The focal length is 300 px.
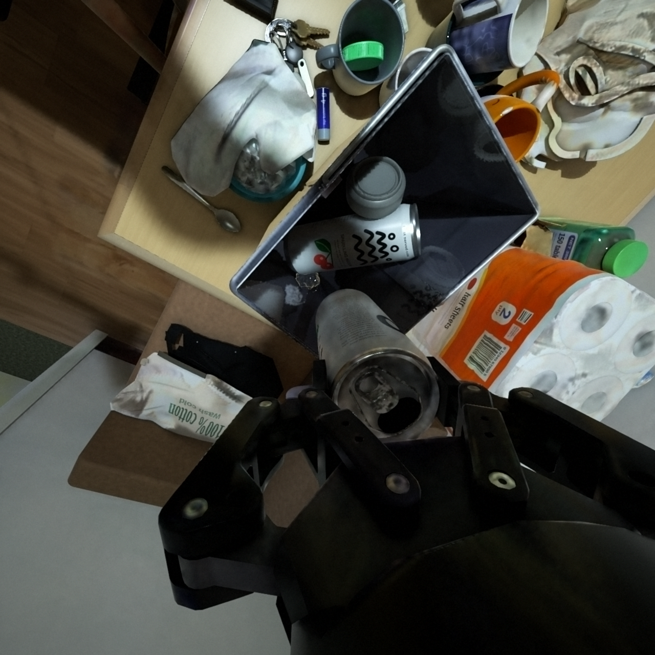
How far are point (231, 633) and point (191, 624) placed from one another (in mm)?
114

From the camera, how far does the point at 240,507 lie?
0.235ft

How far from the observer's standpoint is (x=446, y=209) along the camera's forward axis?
1.152ft

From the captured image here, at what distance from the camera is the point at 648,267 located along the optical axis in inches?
23.91

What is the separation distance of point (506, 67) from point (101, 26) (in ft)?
4.127

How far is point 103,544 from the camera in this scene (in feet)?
2.597

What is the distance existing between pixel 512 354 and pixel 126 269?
1.430 meters

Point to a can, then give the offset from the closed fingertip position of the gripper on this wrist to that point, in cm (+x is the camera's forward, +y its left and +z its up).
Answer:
(333, 250), offset (14.9, 1.9, 10.8)

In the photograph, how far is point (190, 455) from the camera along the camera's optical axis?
39.64 inches

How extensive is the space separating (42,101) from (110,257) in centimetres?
52.7

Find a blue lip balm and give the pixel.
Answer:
(325,95)

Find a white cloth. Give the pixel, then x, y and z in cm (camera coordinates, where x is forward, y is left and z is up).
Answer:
[273,102], at (38.4, 7.0, 28.9)

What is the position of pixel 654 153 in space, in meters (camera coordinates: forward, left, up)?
(0.599, -0.653, 0.348)

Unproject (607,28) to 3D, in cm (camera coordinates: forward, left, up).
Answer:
(41.3, -38.5, 41.1)

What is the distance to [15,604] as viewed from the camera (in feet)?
2.070

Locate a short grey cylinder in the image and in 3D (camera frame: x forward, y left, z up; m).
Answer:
[372, 192], at (0.282, -0.043, 0.127)

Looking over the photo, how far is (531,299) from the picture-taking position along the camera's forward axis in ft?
1.341

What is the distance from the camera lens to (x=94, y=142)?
107.0 cm

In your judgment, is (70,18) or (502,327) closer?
(502,327)

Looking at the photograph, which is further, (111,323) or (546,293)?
(111,323)

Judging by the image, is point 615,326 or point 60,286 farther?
point 60,286
